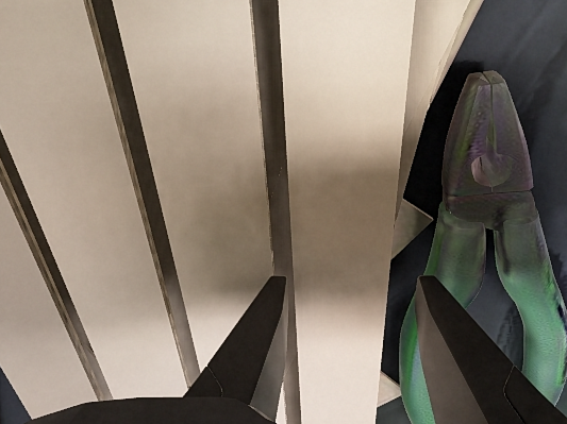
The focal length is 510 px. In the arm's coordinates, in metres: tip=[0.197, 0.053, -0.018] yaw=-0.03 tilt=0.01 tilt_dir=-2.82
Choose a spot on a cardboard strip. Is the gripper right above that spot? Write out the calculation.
Cardboard strip: pixel (349, 111)
Where the gripper would land: (350, 267)
Gap right in the image ≈ -0.001 m
Gap up in the image ≈ 0.046 m
Image right, in the arm's axes = (cos(yaw), sin(yaw)) = (cos(-0.03), sin(-0.03)) = (1.000, -0.030)
Image up, in the arm's axes = (-sin(yaw), cos(yaw)) = (0.030, 1.000)
Move = gap right · image right + gap up · image up = -0.001 · (1.000, -0.030) + 0.046 · (0.030, 1.000) = (0.000, 0.046) m
Target = tip + move = (0.197, 0.053) + (0.000, 0.046) = (0.197, 0.099) m
Length of the move = √(0.000² + 0.046²) = 0.046 m
Lined up (within 0.02 m)? 0.046 ≥ 0.02, so no
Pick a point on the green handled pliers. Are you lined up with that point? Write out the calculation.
Green handled pliers: pixel (479, 115)
Where the gripper would land: (350, 267)
Gap right in the image ≈ 0.029 m
Gap up in the image ≈ 0.042 m
Image right, in the arm's axes = (cos(yaw), sin(yaw)) = (cos(-0.03), sin(-0.03)) = (1.000, -0.030)
Image up, in the arm's axes = (-sin(yaw), cos(yaw)) = (0.030, 1.000)
Move = gap right · image right + gap up · image up = 0.029 · (1.000, -0.030) + 0.042 · (0.030, 1.000) = (0.030, 0.041) m
Target = tip + move = (0.197, 0.053) + (0.030, 0.041) = (0.227, 0.094) m
Length of the move = √(0.030² + 0.041²) = 0.051 m
Lined up (within 0.02 m)? 0.051 ≥ 0.02, so no
